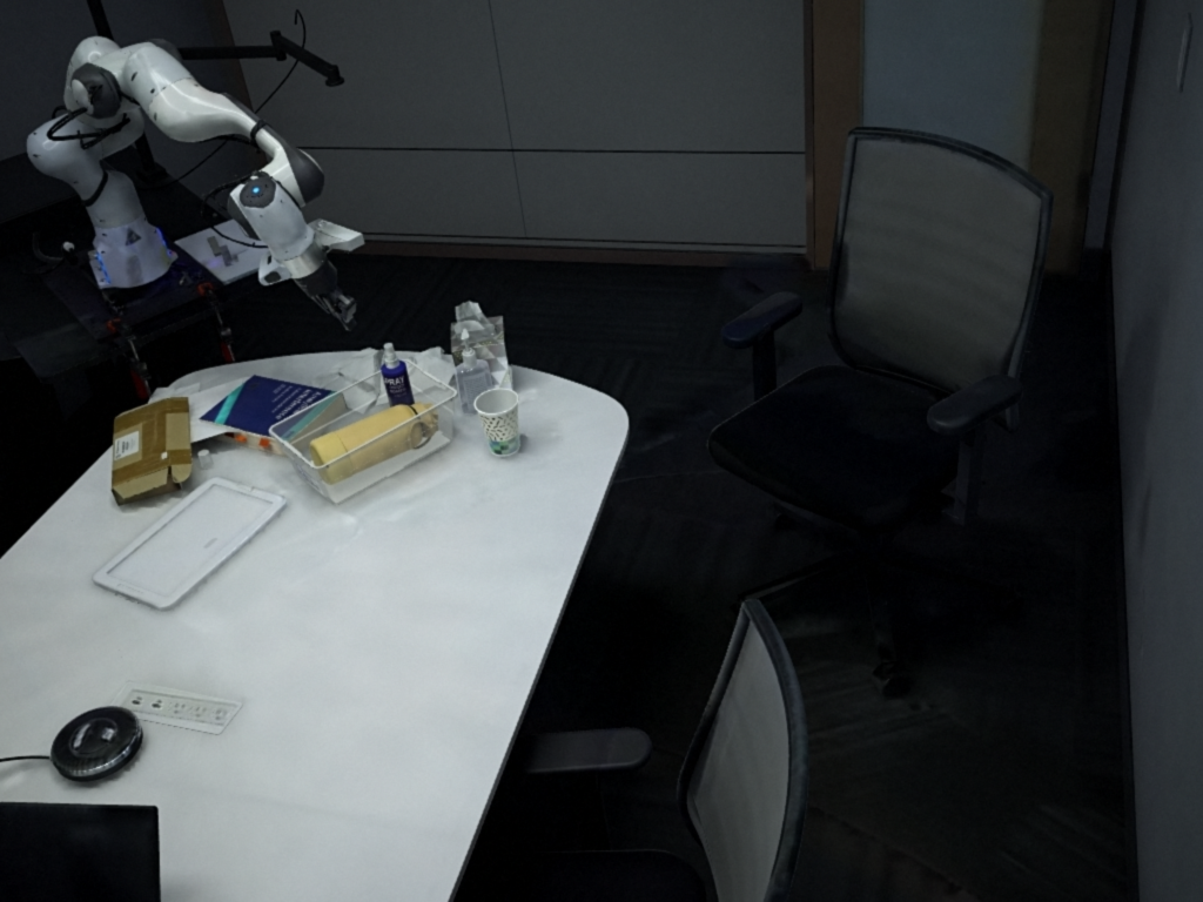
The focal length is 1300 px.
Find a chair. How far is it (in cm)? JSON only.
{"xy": [837, 449], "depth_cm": 278.4}
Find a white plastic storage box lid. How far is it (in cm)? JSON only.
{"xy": [155, 571], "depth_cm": 239.0}
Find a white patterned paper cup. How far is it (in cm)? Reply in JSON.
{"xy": [502, 414], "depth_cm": 249.8}
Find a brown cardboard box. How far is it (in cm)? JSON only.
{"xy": [150, 458], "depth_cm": 259.3}
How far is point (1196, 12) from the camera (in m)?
2.60
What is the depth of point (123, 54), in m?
2.46
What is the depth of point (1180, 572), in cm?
220.1
